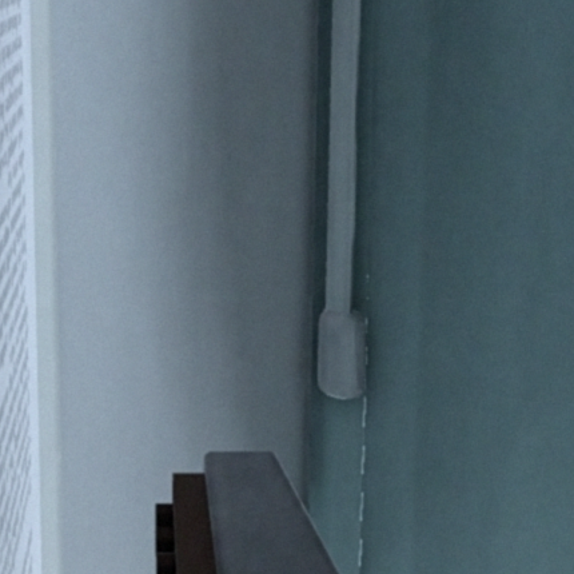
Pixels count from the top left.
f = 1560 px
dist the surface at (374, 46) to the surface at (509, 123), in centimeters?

5.7

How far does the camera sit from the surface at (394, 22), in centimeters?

49.4

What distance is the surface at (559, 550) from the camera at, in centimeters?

47.2

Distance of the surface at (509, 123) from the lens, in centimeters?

46.9

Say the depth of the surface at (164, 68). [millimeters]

335

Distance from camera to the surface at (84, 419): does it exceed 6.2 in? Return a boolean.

true

